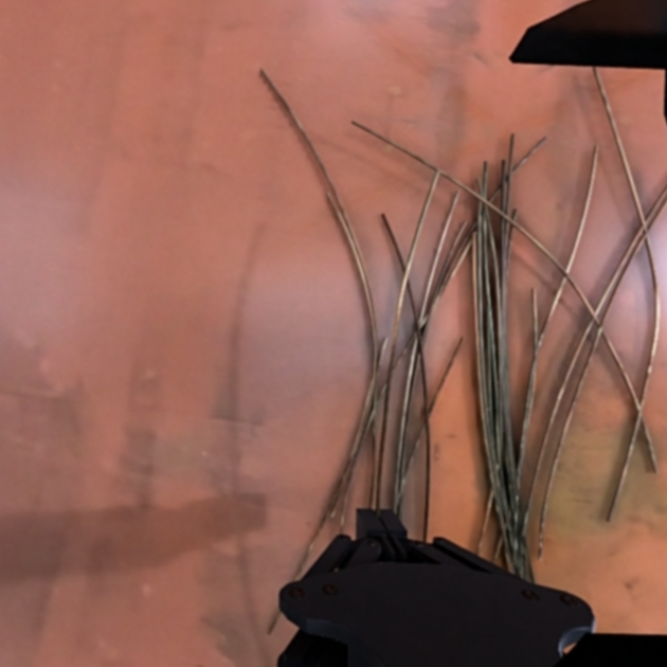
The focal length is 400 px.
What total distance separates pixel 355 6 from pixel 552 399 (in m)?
0.250

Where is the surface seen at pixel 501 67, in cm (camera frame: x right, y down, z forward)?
(9.1, -15.5, 24.4)

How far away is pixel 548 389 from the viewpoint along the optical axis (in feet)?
0.825

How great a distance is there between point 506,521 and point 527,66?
10.06 inches

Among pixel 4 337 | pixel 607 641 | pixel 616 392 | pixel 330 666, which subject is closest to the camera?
pixel 607 641

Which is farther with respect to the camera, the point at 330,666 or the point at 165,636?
the point at 165,636

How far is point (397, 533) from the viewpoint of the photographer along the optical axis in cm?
17.5

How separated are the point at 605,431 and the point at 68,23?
0.382 m

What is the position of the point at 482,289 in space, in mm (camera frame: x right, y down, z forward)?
(78, -26, 244)

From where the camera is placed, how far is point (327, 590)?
0.126 meters

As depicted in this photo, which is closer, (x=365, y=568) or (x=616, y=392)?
(x=365, y=568)

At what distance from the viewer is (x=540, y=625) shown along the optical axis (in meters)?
0.125

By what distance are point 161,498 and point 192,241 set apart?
14.3 centimetres

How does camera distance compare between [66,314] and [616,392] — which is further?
[616,392]

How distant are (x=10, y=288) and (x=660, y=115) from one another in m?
0.383

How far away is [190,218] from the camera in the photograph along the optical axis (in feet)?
0.701

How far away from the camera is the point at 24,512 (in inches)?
7.89

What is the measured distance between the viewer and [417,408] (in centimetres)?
23.8

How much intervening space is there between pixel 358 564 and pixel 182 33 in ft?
0.911

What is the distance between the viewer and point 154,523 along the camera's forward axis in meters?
0.213

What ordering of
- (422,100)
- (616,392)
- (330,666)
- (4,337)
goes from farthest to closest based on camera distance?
(616,392) → (422,100) → (4,337) → (330,666)

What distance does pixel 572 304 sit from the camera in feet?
0.830

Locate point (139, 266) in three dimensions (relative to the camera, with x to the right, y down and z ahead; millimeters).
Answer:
(-112, -39, 209)
